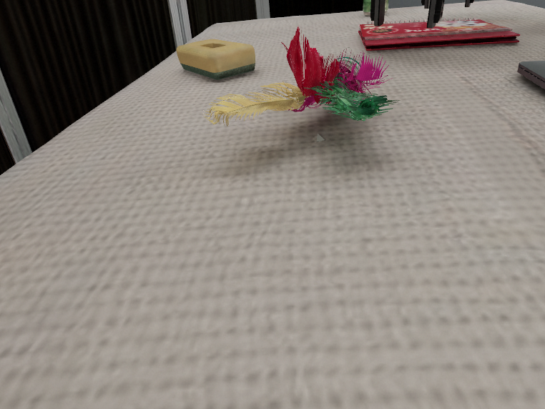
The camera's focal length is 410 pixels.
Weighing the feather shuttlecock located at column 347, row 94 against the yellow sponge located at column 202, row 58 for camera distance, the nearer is the feather shuttlecock.
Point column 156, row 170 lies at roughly 31.1 cm from the camera.
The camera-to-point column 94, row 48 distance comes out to 89.7 cm.
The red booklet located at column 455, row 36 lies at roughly 58.8 cm from the camera.
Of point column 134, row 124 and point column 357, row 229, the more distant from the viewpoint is point column 134, row 124.
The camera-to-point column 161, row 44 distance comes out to 106.0 cm.
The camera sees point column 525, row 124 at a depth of 32.7 cm.
